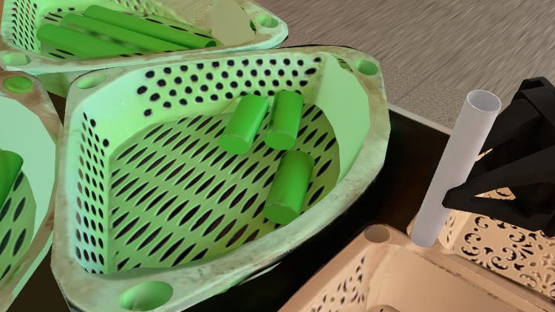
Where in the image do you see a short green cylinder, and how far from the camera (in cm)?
[278,203], 47.4 cm

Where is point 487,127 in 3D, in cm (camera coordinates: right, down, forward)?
(11.5, -1.6, 31.7)

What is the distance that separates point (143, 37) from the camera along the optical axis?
27.40 inches

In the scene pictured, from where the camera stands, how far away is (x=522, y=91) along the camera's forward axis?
382 millimetres

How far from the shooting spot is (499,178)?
1.142ft

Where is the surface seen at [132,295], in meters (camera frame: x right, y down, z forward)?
(-0.091, 0.088, 0.364)

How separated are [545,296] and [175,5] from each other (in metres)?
0.595

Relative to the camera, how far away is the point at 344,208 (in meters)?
0.423

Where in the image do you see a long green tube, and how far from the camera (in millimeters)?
(92, 49), 676 millimeters

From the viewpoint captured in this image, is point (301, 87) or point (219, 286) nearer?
point (219, 286)

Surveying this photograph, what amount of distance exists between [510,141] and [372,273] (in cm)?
13.0

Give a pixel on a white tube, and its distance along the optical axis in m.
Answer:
(431, 224), 0.381 m

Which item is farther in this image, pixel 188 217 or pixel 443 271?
pixel 188 217

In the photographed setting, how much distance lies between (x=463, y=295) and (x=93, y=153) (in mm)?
325

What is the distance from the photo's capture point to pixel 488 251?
46.9 cm

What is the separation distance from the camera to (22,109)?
1.705ft

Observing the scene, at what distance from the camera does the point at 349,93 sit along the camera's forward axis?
57.9 centimetres

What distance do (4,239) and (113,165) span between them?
11.6 cm

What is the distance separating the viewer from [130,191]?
1.679 feet

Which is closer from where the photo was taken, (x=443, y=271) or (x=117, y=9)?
(x=443, y=271)
